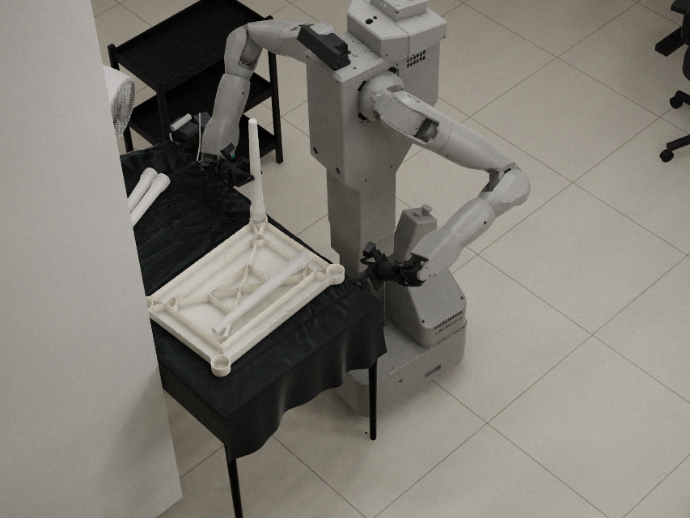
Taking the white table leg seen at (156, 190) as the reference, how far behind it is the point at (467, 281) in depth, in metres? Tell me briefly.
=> Roughly 0.74 m farther from the camera.
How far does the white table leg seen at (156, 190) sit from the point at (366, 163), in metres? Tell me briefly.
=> Best guess: 0.85 m.
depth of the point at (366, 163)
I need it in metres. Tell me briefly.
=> About 4.39 m.
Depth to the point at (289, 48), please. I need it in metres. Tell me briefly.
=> Roughly 4.44 m.
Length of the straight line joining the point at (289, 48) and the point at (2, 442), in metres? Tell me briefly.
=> It's about 1.51 m.
